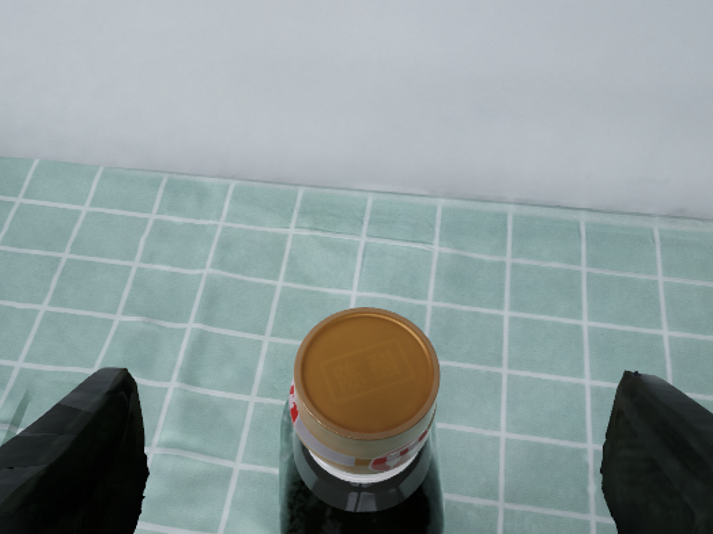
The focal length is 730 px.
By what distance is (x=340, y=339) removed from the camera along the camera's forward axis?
0.537 feet

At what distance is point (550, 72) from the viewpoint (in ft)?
1.347

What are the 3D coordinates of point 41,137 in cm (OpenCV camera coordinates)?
(-21.5, -8.8, 49.7)

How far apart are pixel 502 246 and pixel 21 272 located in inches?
12.13

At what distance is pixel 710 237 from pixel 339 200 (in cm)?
24.4

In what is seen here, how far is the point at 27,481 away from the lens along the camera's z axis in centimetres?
8.1

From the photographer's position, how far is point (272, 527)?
1.217 ft

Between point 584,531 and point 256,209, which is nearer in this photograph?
point 584,531

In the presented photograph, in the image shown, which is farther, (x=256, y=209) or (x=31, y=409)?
(x=256, y=209)

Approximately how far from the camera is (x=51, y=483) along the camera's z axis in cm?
8.1

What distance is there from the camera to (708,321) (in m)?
0.449

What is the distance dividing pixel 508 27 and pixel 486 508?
0.253 meters

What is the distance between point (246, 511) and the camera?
0.375 meters

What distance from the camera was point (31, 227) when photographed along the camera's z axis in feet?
1.570

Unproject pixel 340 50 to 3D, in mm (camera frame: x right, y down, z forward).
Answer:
(-9, -121, 412)

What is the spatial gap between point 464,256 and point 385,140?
0.089 metres

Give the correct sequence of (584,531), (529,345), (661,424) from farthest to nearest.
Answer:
(529,345) → (584,531) → (661,424)
